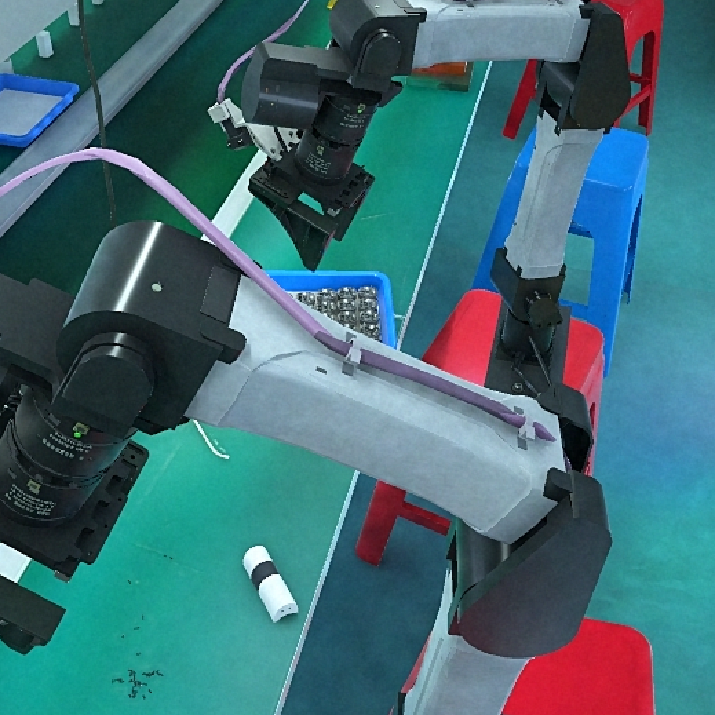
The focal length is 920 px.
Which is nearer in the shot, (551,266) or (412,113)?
(551,266)

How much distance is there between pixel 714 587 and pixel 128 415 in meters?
1.711

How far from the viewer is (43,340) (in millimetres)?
416

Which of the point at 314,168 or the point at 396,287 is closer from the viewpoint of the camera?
the point at 314,168

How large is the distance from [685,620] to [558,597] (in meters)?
1.466

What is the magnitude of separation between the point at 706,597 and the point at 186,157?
51.12 inches

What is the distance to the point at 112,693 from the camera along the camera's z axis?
33.52 inches

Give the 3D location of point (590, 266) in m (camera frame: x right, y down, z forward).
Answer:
(0.658, -0.257, 2.616)

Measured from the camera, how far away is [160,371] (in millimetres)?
389

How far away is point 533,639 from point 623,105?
635 mm

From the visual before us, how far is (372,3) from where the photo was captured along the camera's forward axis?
0.832 meters

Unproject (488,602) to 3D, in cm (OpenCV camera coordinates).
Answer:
(6.7, 12.6, 47.5)

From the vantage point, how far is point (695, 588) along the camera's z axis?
183.5cm

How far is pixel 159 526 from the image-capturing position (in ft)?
3.260

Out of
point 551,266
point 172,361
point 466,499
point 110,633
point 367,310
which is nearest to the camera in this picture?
point 172,361

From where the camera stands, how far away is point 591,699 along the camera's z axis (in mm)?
1120

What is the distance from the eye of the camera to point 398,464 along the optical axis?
44.1 cm

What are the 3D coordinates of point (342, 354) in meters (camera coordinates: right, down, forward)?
(-0.007, -0.001, 0.417)

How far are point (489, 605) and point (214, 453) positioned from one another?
25.33 inches

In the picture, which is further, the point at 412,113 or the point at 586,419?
the point at 412,113

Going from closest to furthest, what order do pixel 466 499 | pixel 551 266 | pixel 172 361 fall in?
1. pixel 172 361
2. pixel 466 499
3. pixel 551 266

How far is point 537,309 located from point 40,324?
2.553ft

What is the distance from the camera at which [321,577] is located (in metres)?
0.962
